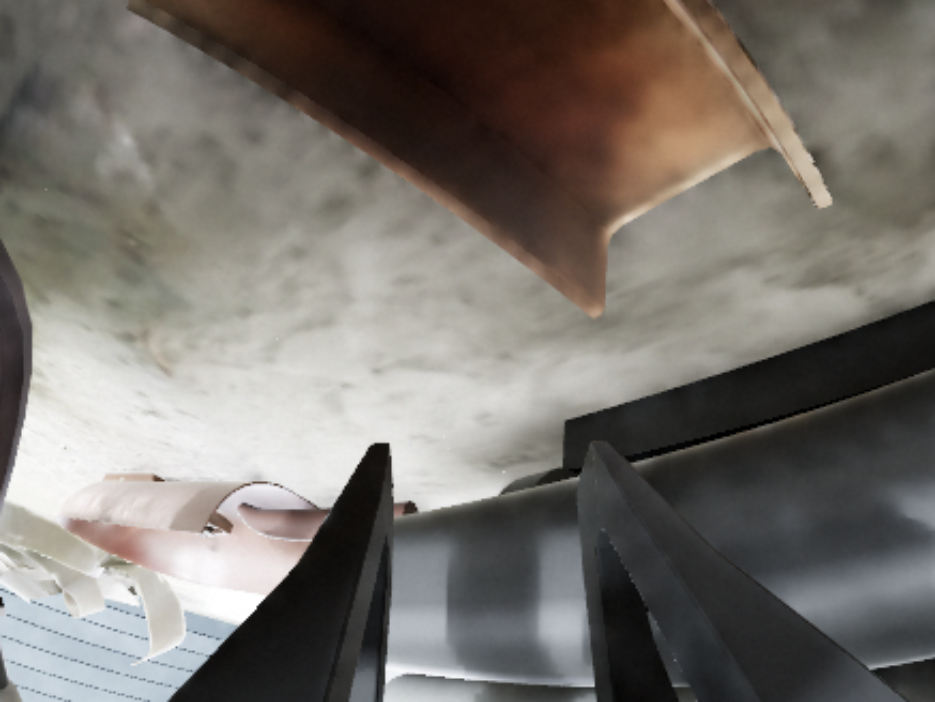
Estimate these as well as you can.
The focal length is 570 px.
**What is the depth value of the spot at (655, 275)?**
167 millimetres.

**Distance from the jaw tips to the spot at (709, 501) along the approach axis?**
12 millimetres.

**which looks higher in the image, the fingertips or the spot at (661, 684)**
The fingertips.

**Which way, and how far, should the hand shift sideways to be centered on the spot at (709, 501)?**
58 millimetres to the right.

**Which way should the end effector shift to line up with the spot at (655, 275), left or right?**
Right.

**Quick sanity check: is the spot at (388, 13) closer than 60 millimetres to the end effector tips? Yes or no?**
No.

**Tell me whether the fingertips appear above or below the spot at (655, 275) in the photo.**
Below.

